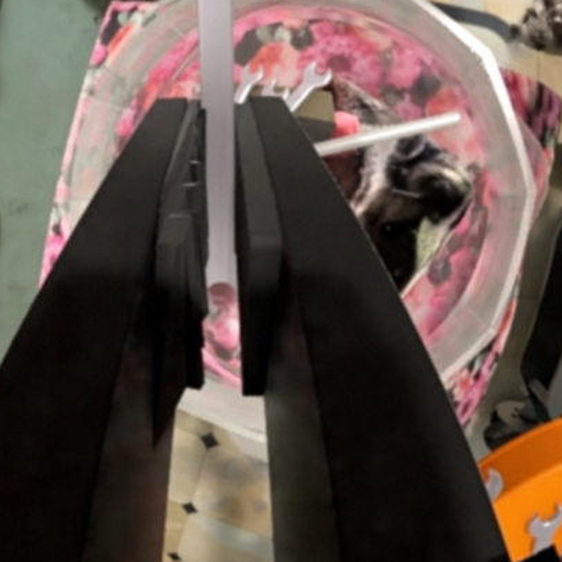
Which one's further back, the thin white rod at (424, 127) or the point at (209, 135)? the thin white rod at (424, 127)
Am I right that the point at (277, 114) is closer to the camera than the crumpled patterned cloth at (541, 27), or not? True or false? true
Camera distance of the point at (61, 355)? about 2.3 cm
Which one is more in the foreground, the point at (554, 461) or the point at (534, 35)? the point at (554, 461)
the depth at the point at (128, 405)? about 2.5 cm
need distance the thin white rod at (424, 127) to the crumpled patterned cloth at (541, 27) about 95.2 cm
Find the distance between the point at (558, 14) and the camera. about 65.5 cm
